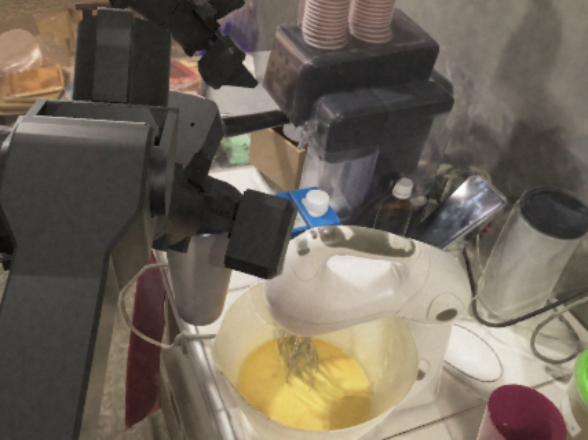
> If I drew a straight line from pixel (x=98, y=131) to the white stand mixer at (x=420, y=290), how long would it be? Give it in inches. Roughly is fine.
18
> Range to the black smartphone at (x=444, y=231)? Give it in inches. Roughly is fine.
36
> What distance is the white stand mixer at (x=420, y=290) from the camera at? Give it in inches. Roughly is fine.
25
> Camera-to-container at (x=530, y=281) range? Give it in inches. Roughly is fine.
35
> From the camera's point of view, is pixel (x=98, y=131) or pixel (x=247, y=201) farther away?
pixel (x=247, y=201)
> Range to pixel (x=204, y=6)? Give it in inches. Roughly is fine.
29
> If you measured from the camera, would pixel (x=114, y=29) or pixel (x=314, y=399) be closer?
pixel (x=114, y=29)
